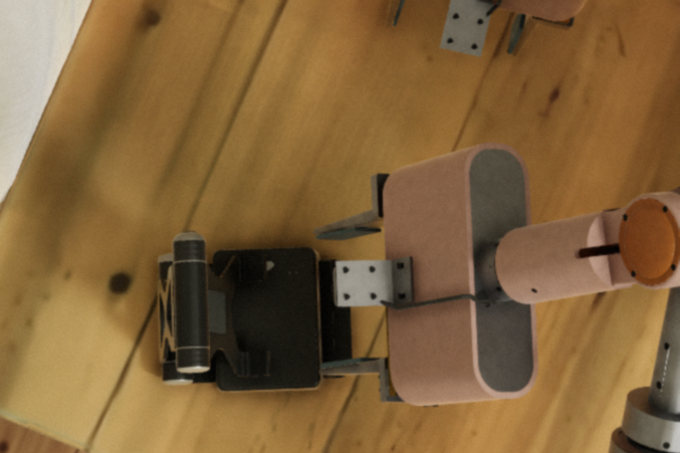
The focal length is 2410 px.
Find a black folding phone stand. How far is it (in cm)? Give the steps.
Location: (239, 297)
Opposite edges: (252, 249), (256, 391)
Apparent span = √((256 - 252)² + (391 - 249)²) = 142 px
True span ≈ 9.7 cm
Distance from the camera = focal length · true span / apparent span = 2410 · 9.7 / 142 = 164.6 cm
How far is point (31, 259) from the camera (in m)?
1.653
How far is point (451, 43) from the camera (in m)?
1.540
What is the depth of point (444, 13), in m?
1.667
